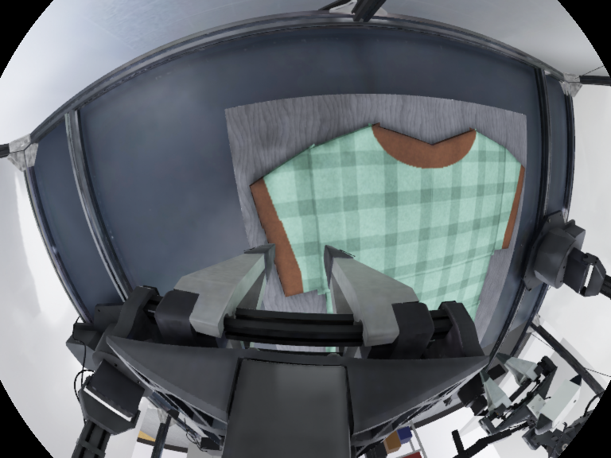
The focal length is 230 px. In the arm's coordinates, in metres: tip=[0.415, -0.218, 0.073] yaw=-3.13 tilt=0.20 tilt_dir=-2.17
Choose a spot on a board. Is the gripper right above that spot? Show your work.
Board: pixel (260, 143)
Spot straight below the gripper: (295, 228)
Offset right in the picture ≈ -0.032 m
Offset up in the picture ≈ 0.075 m
Picture right, in the arm's axes = (cos(yaw), sin(yaw)) = (cos(-3.13), sin(-3.13)) = (-1.000, -0.012)
Picture up, in the arm's axes = (-sin(yaw), cos(yaw)) = (0.012, -1.000)
Move = offset right × picture right + offset up × picture up = -0.032 × (-1.000, -0.012) + 0.075 × (0.012, -1.000) = (0.033, -0.075) m
Goal = tip + move = (0.415, -0.218) + (0.033, -0.075) = (0.448, -0.293) m
Length of the move = √(0.033² + (-0.075)²) = 0.082 m
Lined up (within 0.02 m)? 0.082 ≥ 0.02, so no
